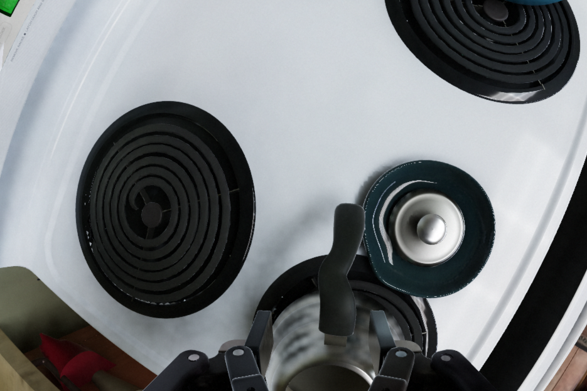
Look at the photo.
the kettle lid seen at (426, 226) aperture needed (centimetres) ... 7.3
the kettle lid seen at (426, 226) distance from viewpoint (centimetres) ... 29.5
